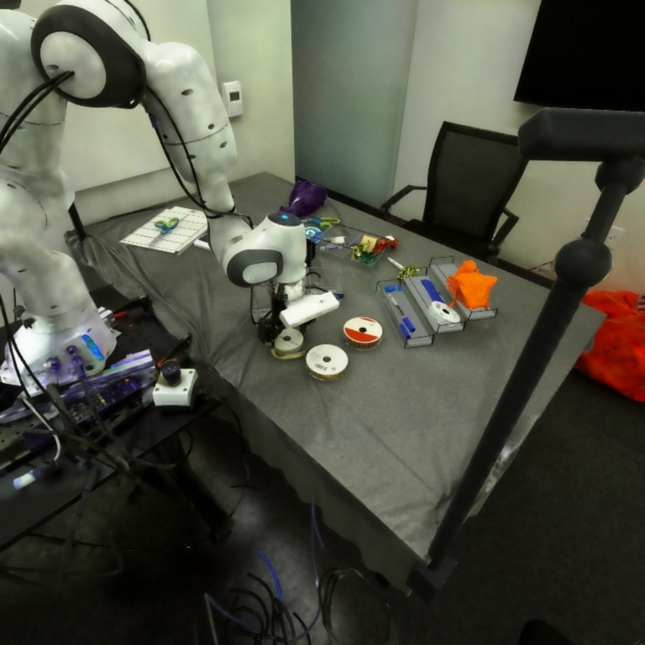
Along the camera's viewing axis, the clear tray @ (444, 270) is 1.15 m out.
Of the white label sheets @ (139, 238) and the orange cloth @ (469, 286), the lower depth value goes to the orange cloth.
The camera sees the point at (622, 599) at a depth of 1.23 m.
